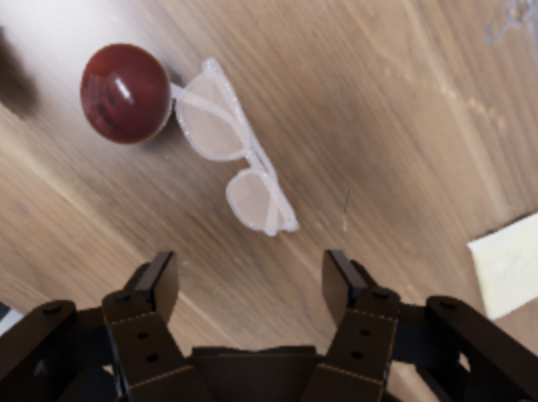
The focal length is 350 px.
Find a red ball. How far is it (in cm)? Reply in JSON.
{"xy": [117, 115], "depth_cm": 20.5}
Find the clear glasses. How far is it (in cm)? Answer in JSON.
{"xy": [219, 131], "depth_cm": 24.4}
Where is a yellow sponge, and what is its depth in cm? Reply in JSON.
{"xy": [529, 273], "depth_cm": 35.9}
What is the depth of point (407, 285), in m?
0.36
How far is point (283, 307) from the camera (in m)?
0.34
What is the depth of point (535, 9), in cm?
26.7
